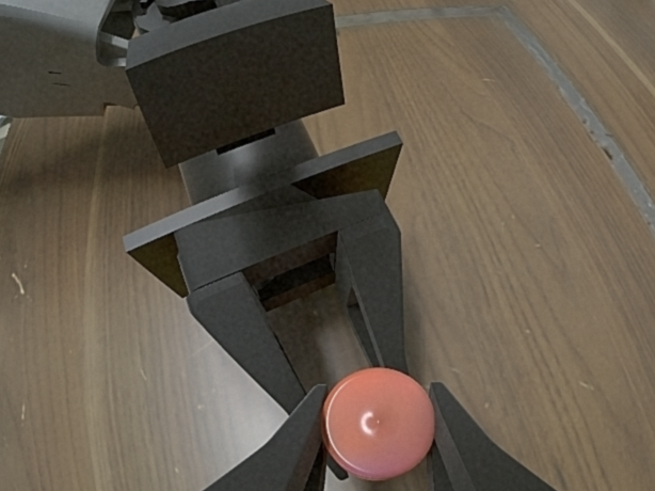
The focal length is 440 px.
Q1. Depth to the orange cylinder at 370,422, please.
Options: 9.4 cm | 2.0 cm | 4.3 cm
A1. 9.4 cm

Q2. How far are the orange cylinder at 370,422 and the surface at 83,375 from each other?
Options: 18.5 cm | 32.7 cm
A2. 18.5 cm

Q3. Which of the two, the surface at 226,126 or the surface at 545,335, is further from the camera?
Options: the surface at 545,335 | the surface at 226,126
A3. the surface at 545,335

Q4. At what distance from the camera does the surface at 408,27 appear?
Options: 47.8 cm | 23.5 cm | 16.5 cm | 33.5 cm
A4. 33.5 cm

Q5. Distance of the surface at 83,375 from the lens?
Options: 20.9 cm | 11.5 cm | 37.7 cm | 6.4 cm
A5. 20.9 cm

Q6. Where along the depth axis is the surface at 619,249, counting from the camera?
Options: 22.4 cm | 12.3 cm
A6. 22.4 cm

